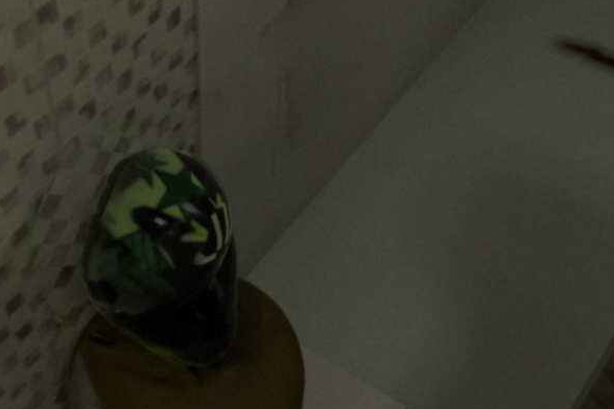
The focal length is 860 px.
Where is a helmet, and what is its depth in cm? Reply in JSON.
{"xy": [159, 216], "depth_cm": 107.7}
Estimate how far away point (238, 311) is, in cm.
137.1
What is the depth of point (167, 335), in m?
1.168
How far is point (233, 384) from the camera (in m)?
1.281
